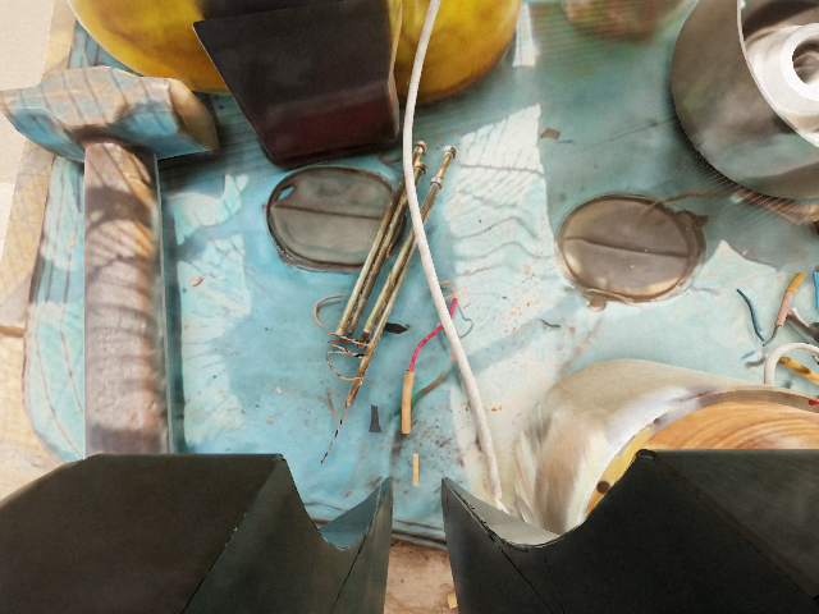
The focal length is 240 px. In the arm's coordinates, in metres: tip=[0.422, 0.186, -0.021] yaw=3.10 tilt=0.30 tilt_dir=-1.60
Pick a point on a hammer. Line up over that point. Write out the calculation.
Hammer: at (135, 347)
Spot straight below the gripper: (415, 449)
Error right in the picture ≈ -0.131 m
Error up in the picture ≈ 0.057 m
Picture right, in the arm's axes = (cos(yaw), sin(yaw)) = (cos(3.10), sin(3.10)) = (-0.999, 0.042)
Picture up, in the arm's axes = (-sin(yaw), cos(yaw)) = (-0.042, -0.999)
Move = error right × picture right + error up × picture up = -0.131 × (-0.999, 0.042) + 0.057 × (-0.042, -0.999) = (0.128, -0.062) m
Target = tip + move = (0.422, 0.186) + (0.128, -0.062) = (0.550, 0.124) m
Distance to move = √(0.128² + (-0.062)²) = 0.142 m
Lined up already (within 0.02 m)? 0.142 ≥ 0.02, so no
